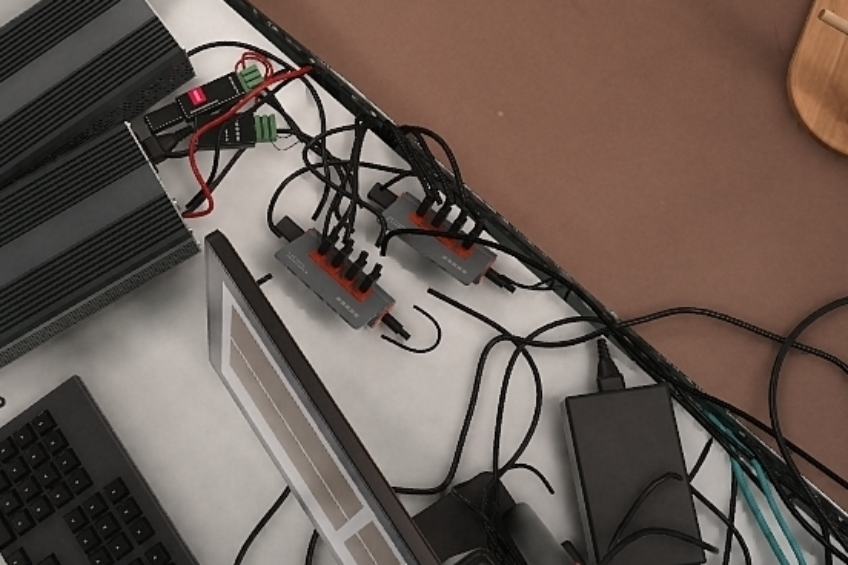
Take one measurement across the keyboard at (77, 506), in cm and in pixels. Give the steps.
Physical size ≈ 13.1 cm
Endpoints: (1, 555), (138, 468)
Apparent size = √((138 - 1)² + (555 - 468)²) = 162 px
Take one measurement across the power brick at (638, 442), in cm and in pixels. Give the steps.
Physical size ≈ 8.6 cm
Endpoints: (570, 457), (678, 434)
Apparent size = √((678 - 570)² + (457 - 434)²) = 110 px
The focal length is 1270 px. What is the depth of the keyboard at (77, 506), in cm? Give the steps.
Distance = focal length × physical size / apparent size = 1270 × 13.1 / 162 = 102.7 cm
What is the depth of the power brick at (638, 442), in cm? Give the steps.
Distance = focal length × physical size / apparent size = 1270 × 8.6 / 110 = 99.3 cm
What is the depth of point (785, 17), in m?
1.110
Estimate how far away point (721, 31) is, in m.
1.111
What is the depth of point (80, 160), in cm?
106.7
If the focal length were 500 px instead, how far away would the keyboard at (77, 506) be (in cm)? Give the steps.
Distance = focal length × physical size / apparent size = 500 × 13.1 / 162 = 40.4 cm
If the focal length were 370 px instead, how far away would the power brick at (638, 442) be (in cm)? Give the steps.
Distance = focal length × physical size / apparent size = 370 × 8.6 / 110 = 28.9 cm
